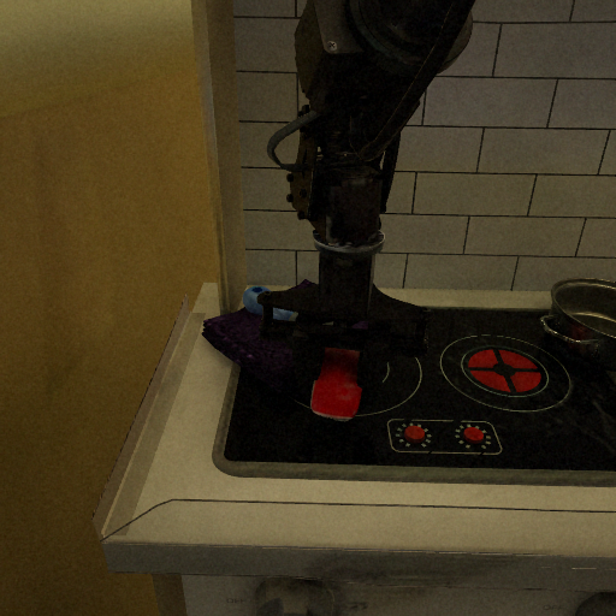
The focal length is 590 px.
Input: Range to the surface at (383, 114) in millimetres? Tell me briefly.
Output: 256 mm or so.
Input: Range to the surface at (314, 442) in millimetres? Tell me briefly.
Output: 364 mm or so.
Input: Range to the surface at (332, 596) in millimetres? Tell me briefly.
Output: 337 mm or so.
Input: Range to the surface at (218, 264) in millimetres? Tell me briefly.
Output: 456 mm or so.
Input: Range to the surface at (342, 428) in millimetres? Tell me briefly.
Output: 375 mm or so.
Input: Range to the surface at (324, 223) in millimetres? Tell me briefly.
Output: 305 mm or so.
